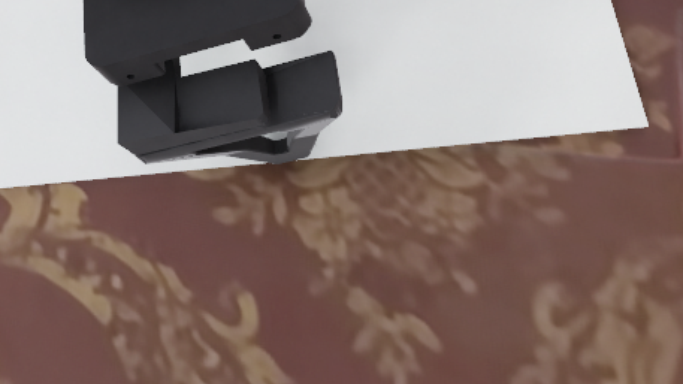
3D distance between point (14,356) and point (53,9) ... 14.3 centimeters
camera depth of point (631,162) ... 33.9 centimeters
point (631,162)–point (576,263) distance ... 4.9 centimeters
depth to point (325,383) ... 29.8 centimeters
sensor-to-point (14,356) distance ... 29.1 centimeters
